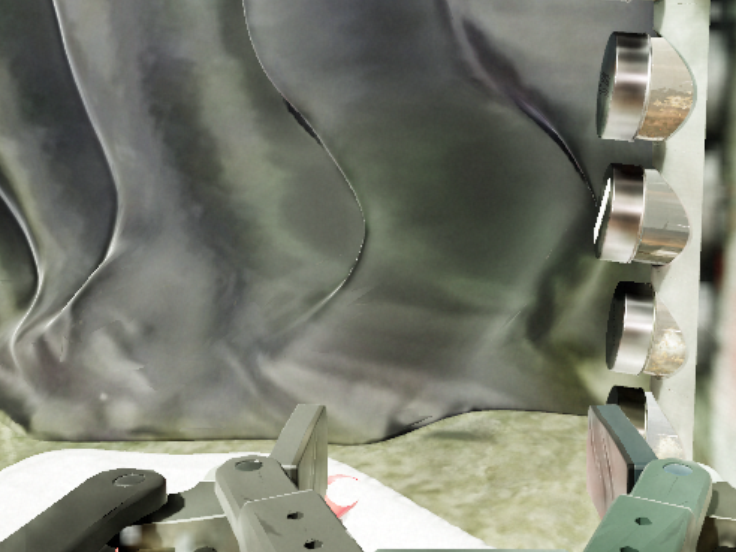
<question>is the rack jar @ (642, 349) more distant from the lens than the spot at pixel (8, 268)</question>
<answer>Nope.</answer>
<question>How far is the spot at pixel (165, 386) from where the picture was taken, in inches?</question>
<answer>22.5</answer>
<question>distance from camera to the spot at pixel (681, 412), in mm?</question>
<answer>335</answer>
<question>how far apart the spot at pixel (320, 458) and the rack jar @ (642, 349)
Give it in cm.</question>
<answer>20.8</answer>
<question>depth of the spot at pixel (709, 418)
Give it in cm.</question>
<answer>27.6</answer>
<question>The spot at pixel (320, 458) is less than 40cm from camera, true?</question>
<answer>Yep.</answer>
